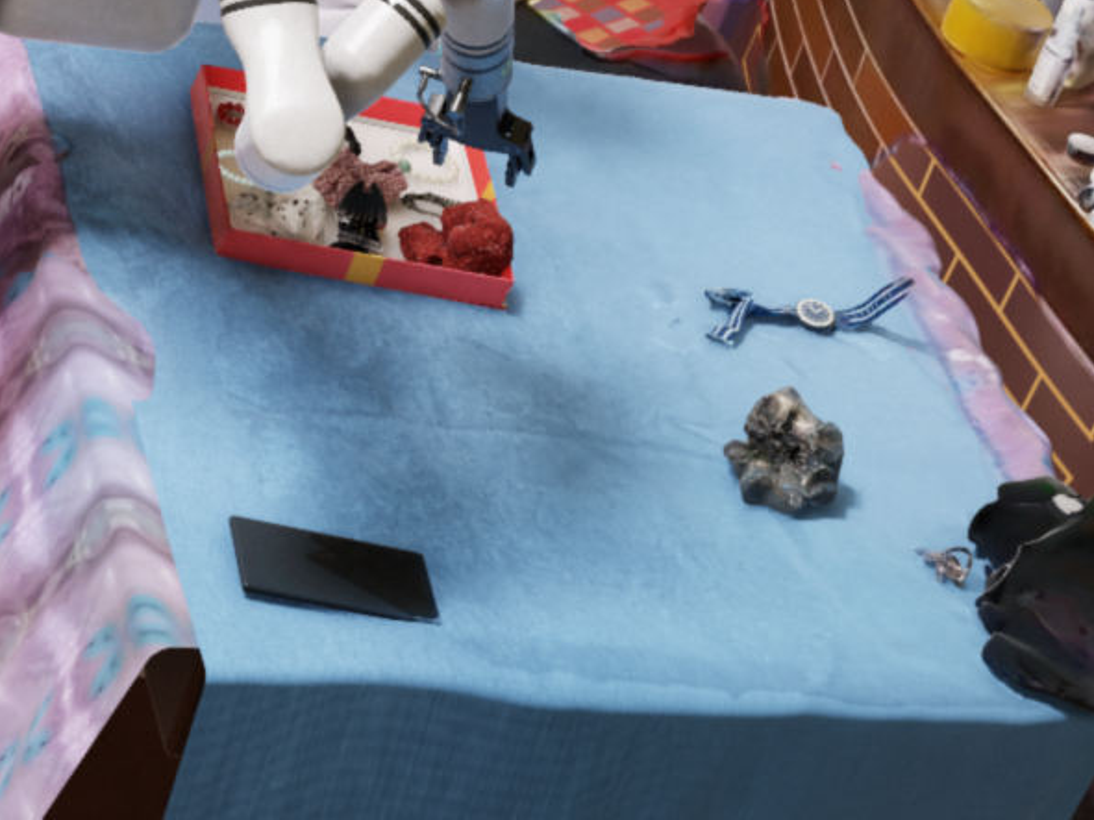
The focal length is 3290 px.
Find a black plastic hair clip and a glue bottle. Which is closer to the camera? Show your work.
Black plastic hair clip: pixel (354, 198), depth ≈ 290.9 cm
Glue bottle: pixel (1052, 58), depth ≈ 334.0 cm
Compare the depths: 290.9 < 334.0
Answer: black plastic hair clip
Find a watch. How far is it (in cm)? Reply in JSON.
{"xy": [893, 293], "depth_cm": 303.0}
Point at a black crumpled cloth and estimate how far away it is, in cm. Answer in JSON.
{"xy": [1041, 632], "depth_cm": 270.8}
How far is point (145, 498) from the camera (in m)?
2.510
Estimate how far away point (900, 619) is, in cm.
271.3
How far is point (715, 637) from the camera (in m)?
2.603
